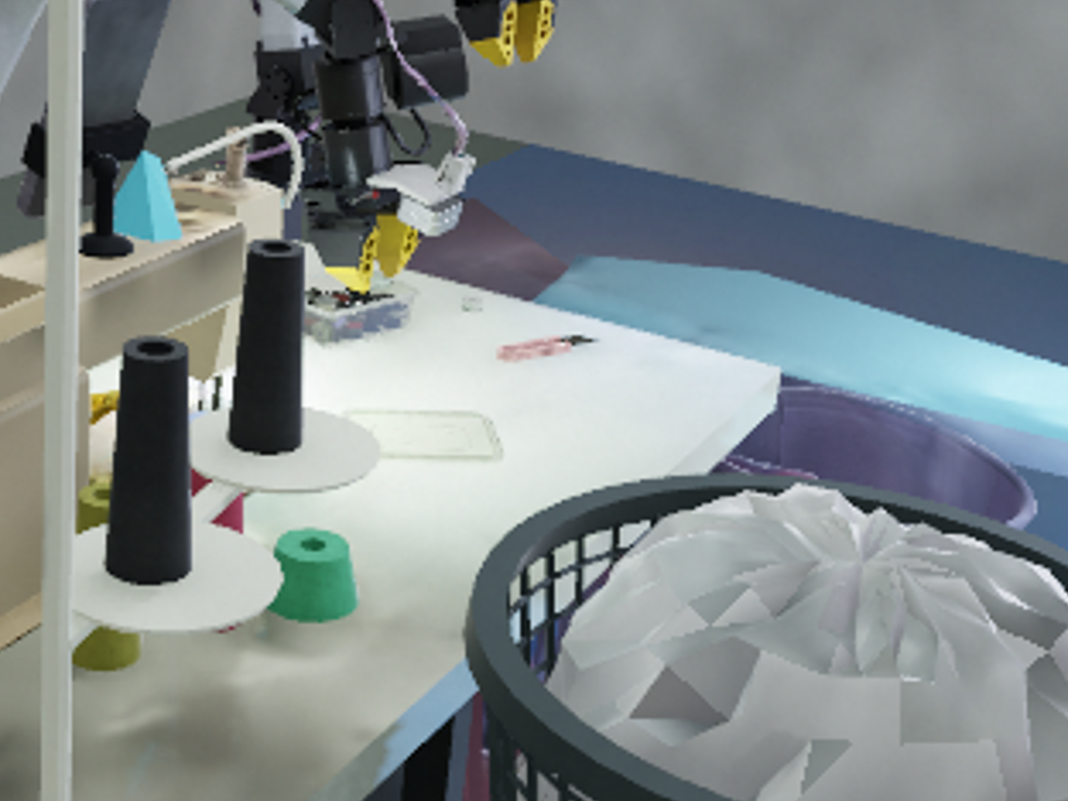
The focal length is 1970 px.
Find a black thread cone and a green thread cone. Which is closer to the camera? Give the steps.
Black thread cone: at (145, 412), depth ≈ 92.2 cm
Green thread cone: at (333, 597), depth ≈ 129.8 cm
Compare the depths: 92.2 < 129.8
Answer: black thread cone
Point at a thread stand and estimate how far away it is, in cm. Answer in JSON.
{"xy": [80, 604], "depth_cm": 93.3}
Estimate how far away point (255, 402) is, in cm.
109.2
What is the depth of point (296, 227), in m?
2.20
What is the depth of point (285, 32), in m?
2.08
